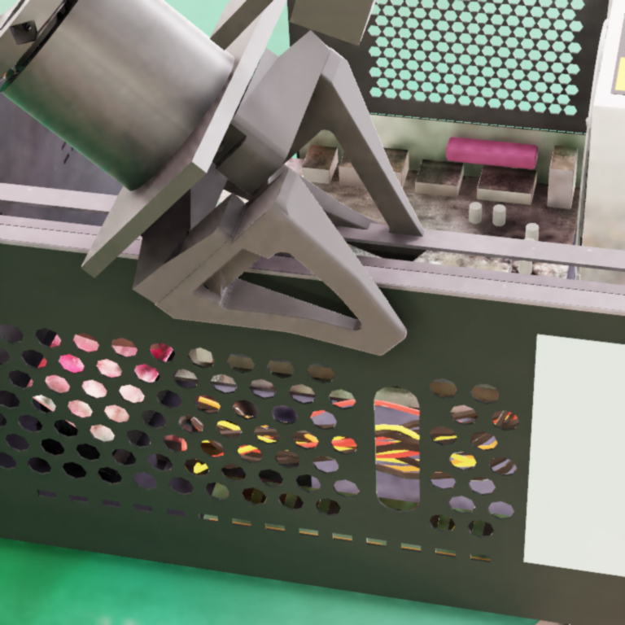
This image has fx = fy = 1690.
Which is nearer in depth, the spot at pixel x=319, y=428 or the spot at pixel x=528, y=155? The spot at pixel x=319, y=428.
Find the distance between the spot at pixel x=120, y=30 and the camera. 53.4 cm.
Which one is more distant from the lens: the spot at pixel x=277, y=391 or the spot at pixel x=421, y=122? The spot at pixel x=421, y=122.
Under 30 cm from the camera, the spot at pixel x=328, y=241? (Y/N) N.
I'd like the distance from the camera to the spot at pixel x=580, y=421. 60.7 cm.
